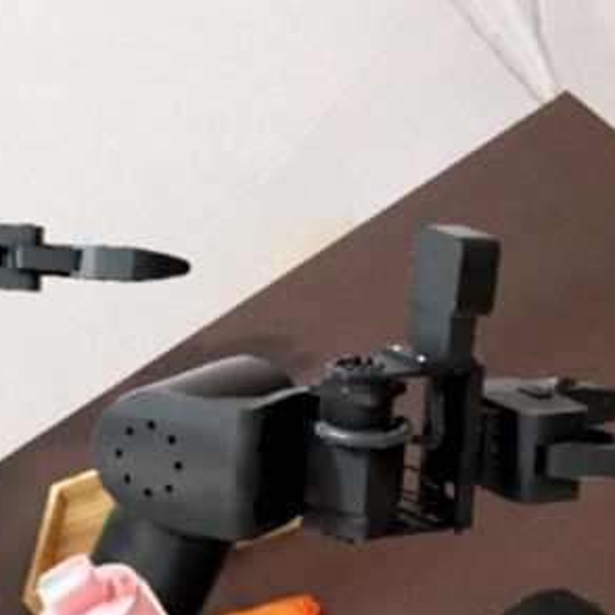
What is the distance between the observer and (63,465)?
7.457 feet

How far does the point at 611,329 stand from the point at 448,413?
1.963 feet

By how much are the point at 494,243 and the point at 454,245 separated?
2.4cm

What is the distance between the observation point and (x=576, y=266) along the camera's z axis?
2111 mm

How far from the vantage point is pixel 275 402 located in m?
1.37

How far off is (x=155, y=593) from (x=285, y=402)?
0.15m

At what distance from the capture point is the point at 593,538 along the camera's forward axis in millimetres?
1815

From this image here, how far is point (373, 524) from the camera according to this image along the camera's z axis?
1.39 metres

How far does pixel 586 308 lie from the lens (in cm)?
205.4

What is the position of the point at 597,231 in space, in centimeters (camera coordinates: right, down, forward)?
(24.9, -6.6, 213.9)

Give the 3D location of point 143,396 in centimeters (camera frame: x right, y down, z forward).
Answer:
(-9.1, 4.9, 137.8)

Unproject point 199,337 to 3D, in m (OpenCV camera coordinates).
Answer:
(-0.101, 0.028, 2.334)

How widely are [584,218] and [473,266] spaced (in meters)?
0.79

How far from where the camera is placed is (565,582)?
5.878ft

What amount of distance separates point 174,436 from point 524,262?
0.83 meters

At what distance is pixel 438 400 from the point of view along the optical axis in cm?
141.8

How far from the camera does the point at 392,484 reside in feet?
4.60
